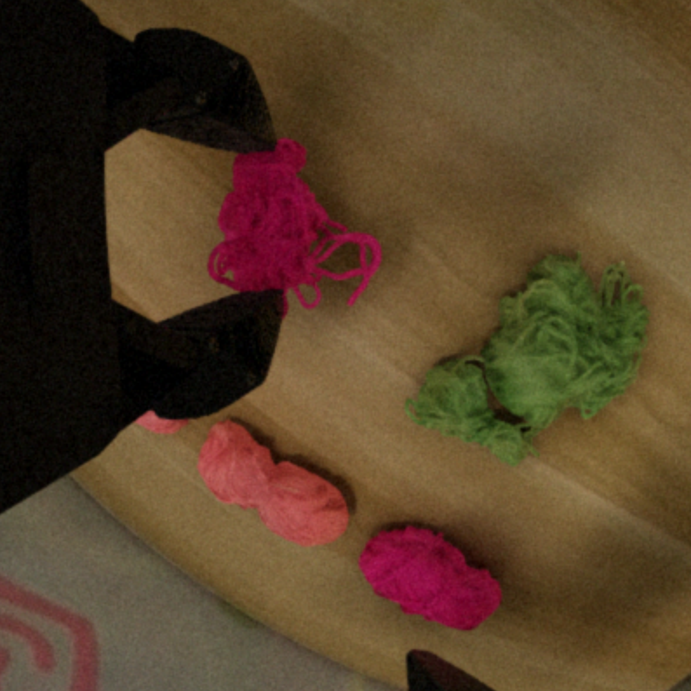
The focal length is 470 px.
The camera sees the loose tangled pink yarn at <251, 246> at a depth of 0.189 metres.
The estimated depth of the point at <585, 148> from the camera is 0.221 metres.
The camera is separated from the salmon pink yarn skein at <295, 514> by 0.273 metres.
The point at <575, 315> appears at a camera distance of 0.215 metres.
